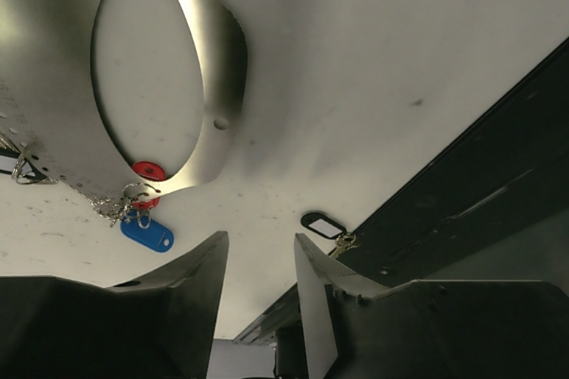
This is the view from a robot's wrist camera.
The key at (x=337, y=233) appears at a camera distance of 22.9 cm.
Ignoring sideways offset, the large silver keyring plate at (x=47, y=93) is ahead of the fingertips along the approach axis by 3.6 cm.
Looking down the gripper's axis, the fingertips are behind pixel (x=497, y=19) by 4.1 cm.
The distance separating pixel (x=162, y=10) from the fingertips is 10.8 cm.
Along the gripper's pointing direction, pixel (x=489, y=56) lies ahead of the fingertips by 4.2 cm.
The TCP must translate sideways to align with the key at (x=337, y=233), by 6.4 cm to the right.
